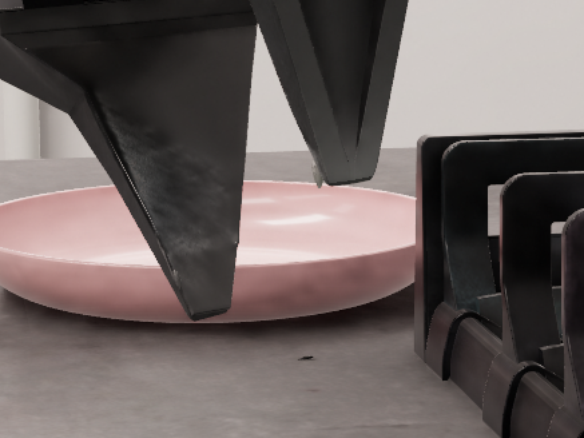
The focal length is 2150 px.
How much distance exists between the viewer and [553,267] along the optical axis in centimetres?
74.6

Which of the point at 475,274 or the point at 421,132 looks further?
the point at 421,132

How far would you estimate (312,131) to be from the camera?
38.4 cm

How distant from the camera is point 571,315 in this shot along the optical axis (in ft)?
1.955

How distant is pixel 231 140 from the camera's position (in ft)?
1.566

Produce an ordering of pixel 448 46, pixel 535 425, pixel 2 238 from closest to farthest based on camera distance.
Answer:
pixel 535 425
pixel 2 238
pixel 448 46

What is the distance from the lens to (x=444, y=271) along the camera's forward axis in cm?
73.4

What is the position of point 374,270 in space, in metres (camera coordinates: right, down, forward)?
(0.031, 0.019, 0.793)

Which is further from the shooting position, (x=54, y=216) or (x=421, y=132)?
(x=421, y=132)

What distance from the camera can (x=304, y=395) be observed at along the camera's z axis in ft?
2.302

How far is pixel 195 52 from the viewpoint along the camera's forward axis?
1.590ft

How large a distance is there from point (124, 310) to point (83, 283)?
0.018 metres

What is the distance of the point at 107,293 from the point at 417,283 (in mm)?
115

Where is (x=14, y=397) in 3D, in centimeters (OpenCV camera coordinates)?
(-9.1, 5.8, 70.3)

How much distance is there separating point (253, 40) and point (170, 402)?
229 mm

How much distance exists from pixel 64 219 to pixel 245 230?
80mm

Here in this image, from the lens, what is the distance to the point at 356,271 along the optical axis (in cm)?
78.7

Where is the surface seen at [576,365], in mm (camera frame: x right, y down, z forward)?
(78, 40, 591)

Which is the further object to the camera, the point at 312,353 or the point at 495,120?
the point at 495,120

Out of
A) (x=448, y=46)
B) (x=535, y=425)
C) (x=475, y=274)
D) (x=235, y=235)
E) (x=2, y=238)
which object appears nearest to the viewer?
(x=235, y=235)

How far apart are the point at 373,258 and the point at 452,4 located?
1156mm

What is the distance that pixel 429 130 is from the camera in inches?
76.30

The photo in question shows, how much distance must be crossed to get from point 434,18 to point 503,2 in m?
0.064
